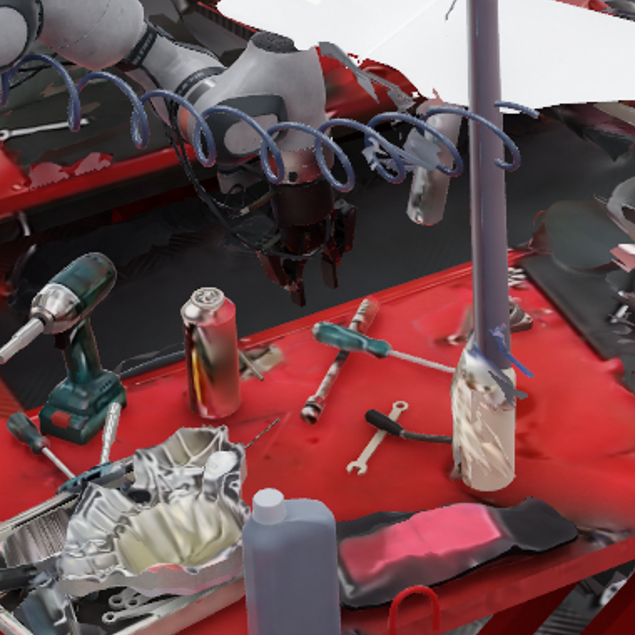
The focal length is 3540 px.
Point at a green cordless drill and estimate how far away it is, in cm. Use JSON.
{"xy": [82, 420], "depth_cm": 429.2}
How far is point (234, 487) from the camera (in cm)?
405.1
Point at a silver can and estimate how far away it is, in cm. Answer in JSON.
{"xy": [214, 385], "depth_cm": 431.9}
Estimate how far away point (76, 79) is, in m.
5.630
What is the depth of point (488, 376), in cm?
413.1
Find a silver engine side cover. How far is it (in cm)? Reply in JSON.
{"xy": [193, 547], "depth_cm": 406.1}
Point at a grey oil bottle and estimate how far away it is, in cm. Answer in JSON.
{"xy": [291, 617], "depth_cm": 394.2}
